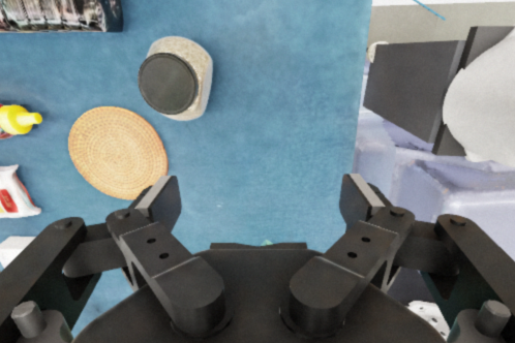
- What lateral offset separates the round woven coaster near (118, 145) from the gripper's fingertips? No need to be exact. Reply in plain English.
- Best guess: 0.22 meters to the left.
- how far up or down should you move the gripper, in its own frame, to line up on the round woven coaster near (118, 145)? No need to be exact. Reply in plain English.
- For the arm to point straight at the round woven coaster near (118, 145), its up/down shift in gripper coordinates is 0.06 meters down.
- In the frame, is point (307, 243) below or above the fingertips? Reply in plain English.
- In the frame, point (307, 243) is below the fingertips.
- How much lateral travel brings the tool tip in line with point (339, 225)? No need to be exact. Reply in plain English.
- Roughly 0.15 meters to the right.
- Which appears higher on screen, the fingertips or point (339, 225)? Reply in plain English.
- The fingertips are higher in the image.
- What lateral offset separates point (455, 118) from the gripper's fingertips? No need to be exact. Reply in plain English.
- 0.27 meters to the right, roughly.
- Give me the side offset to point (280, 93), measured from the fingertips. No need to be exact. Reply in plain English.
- 0.03 meters to the right to line up with point (280, 93).
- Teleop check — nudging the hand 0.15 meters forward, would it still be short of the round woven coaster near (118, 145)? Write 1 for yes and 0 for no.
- 1
